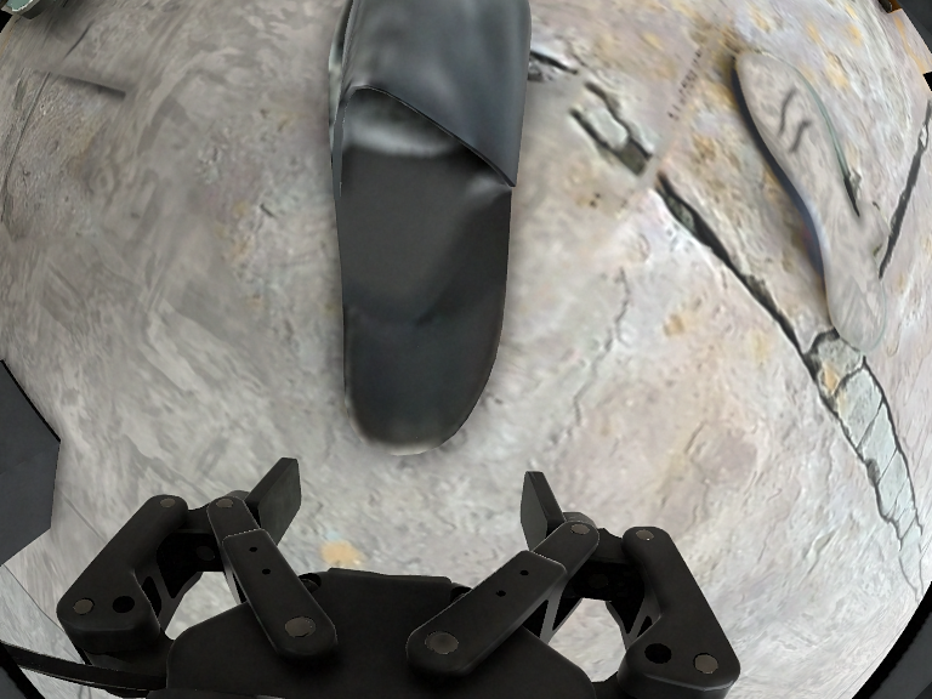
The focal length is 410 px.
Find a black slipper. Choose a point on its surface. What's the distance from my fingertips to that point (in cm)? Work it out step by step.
Where the fingertips would meet: at (411, 475), depth: about 16.1 cm
Black slipper: at (437, 229), depth: about 20.6 cm
Ahead = object depth - fingertip depth = 20.6 - 16.1 = 4.5 cm
Right of the fingertips: about 0.7 cm
Down from the fingertips: about -11.3 cm
Total distance = sqrt(ahead^2 + right^2 + down^2) = sqrt(4.5^2 + 0.7^2 + (-11.3)^2) = 12.2 cm
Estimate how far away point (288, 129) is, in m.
0.207
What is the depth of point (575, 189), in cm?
22.0
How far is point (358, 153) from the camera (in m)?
0.197
